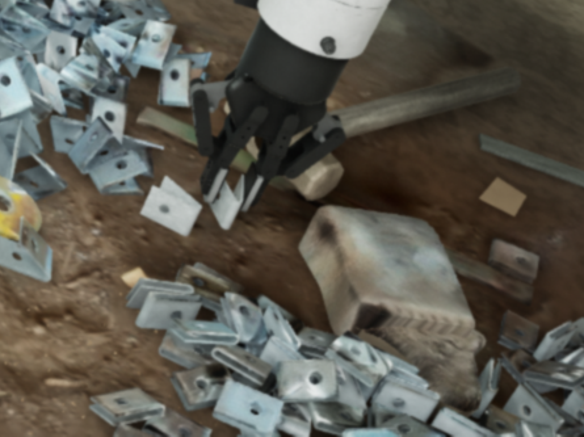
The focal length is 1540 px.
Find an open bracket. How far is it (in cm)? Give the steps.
Position in the image: (61, 4)
Opposite edges: (52, 2), (96, 15)
Size in the image = √((96 − 52)² + (15 − 2)²) = 46 px
Real size ≈ 4.3 cm
Depth = focal length × real size ÷ size in the image = 1540 × 4.3 ÷ 46 = 144.0 cm
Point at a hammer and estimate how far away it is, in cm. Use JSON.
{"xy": [373, 117], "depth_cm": 139.1}
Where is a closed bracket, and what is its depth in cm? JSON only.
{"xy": [551, 373], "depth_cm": 119.3}
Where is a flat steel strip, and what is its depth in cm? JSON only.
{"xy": [517, 288], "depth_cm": 131.5}
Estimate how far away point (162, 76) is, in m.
1.367
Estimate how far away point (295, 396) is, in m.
1.073
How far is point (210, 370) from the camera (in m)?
1.077
